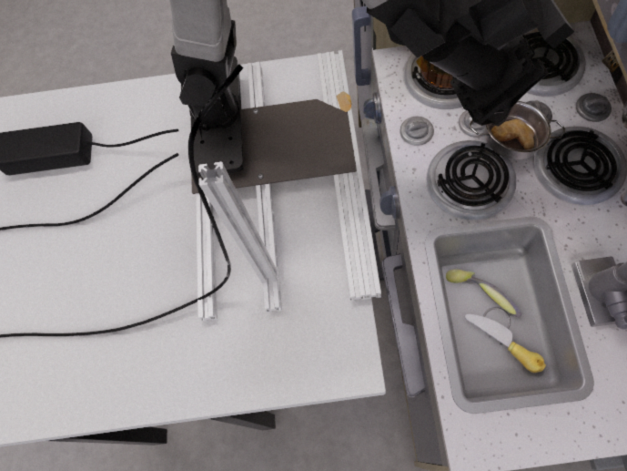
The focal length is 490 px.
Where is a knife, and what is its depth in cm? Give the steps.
Location: (532, 362)
Edges: (474, 314), (543, 369)
Apparent size = √((543 − 474)² + (369 − 314)²) = 88 px
Physical size ≈ 12.2 cm
Depth = focal length × physical size / apparent size = 490 × 12.2 / 88 = 67.9 cm
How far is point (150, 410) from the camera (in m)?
0.607
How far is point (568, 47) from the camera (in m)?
0.822
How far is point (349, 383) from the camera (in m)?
0.607
